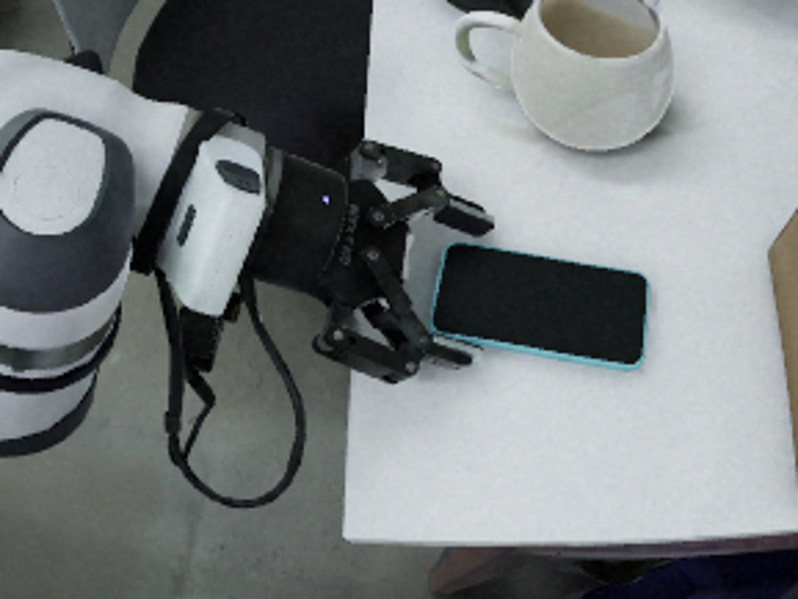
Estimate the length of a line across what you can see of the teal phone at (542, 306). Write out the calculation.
Actual span ≈ 14.1 cm
Edge pixels: (436, 288), (648, 324)
Span in the image = √((648 − 436)² + (324 − 288)²) = 215 px
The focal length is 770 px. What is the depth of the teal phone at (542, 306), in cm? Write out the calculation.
Distance from the camera = focal length × actual span ÷ span in the image = 770 × 14.1 ÷ 215 = 50.5 cm
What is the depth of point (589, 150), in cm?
56.0
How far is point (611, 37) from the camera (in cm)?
56.8
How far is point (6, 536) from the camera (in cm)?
117.3
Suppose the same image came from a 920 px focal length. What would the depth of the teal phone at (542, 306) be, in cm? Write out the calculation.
Distance from the camera = focal length × actual span ÷ span in the image = 920 × 14.1 ÷ 215 = 60.3 cm
